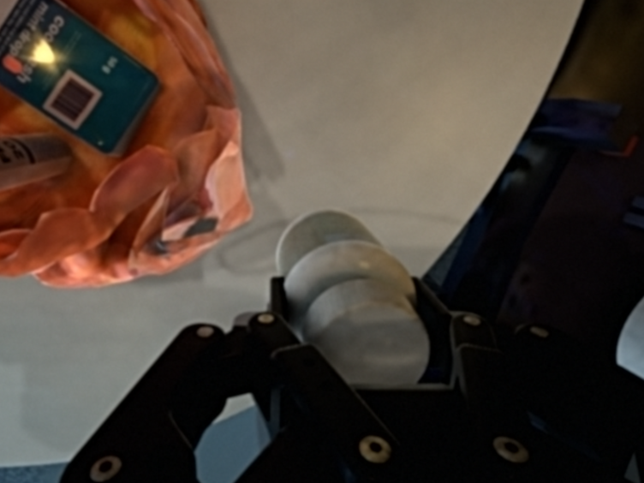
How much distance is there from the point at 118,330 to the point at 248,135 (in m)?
0.189

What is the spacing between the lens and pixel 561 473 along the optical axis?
0.256ft

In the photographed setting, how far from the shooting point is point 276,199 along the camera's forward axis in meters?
0.283

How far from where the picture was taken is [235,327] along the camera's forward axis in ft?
0.407

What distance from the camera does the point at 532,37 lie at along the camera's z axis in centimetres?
28.0

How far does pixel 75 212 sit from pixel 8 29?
12.5 centimetres

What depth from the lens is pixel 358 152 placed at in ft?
0.928

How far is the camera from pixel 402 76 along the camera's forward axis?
273mm

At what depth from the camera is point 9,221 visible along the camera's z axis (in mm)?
248

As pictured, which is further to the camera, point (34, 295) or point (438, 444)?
point (34, 295)

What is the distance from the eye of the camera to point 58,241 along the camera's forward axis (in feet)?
0.503

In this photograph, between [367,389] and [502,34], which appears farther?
[502,34]

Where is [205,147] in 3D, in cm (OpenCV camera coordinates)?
(-6.8, -5.5, 21.5)

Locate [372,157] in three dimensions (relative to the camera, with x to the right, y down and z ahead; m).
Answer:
(0.036, -0.062, 0.286)

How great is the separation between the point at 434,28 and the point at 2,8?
26.2 centimetres

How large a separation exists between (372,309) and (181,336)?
0.190 ft

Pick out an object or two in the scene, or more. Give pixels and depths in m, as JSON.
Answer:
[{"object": "small tube", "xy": [56, 154], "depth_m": 0.225}]

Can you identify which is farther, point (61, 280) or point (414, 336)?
point (61, 280)
